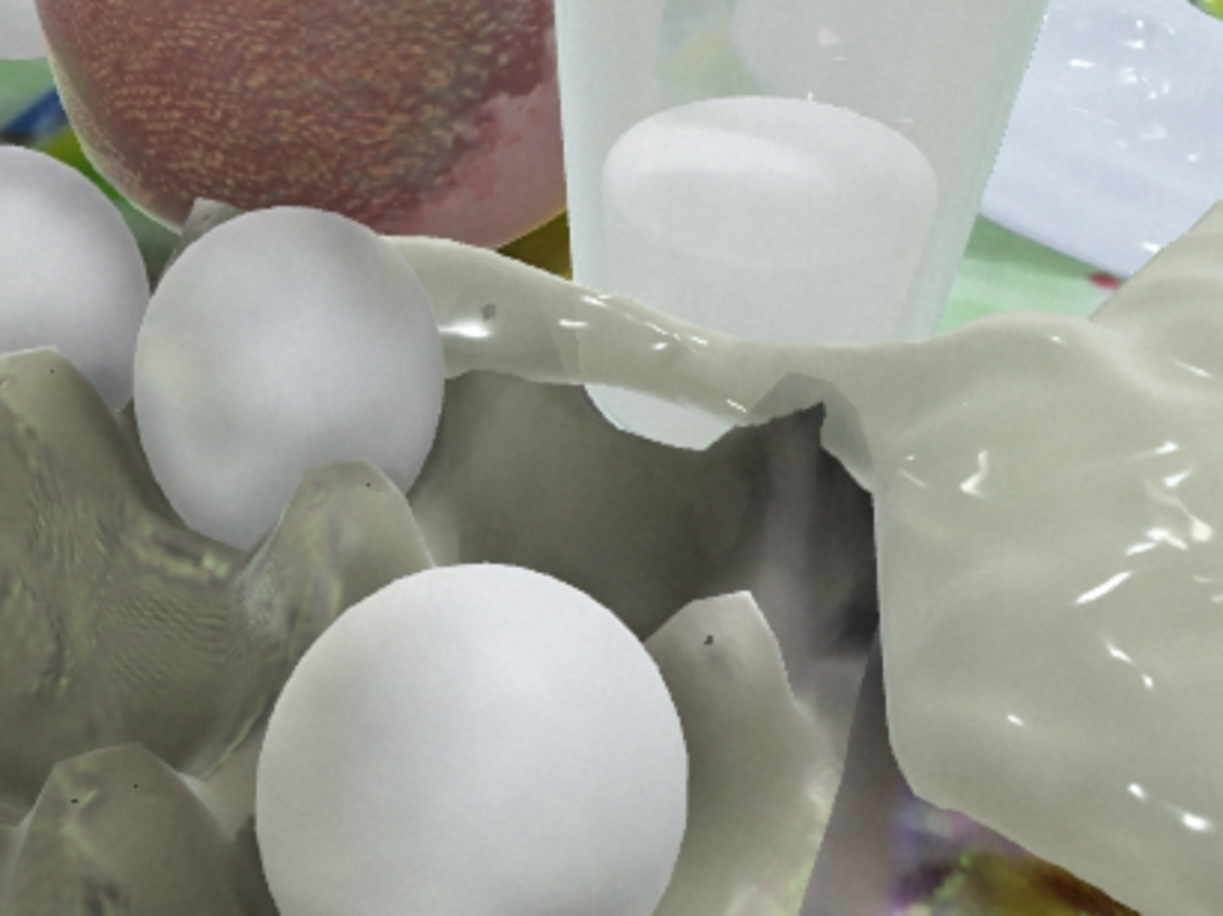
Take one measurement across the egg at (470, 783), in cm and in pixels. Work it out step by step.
Physical span ≈ 4.1 cm
Edge pixels: (256, 783), (685, 783)
Span in the image = 685 − 256 = 429 px
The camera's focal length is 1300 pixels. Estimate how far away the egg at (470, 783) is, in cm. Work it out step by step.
Depth = focal length × physical span / span in the image = 1300 × 4.1 / 429 = 12.4 cm
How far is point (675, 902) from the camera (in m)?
0.140
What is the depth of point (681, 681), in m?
0.142
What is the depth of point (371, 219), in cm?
24.4
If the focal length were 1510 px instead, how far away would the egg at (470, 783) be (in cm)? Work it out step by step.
Depth = focal length × physical span / span in the image = 1510 × 4.1 / 429 = 14.4 cm
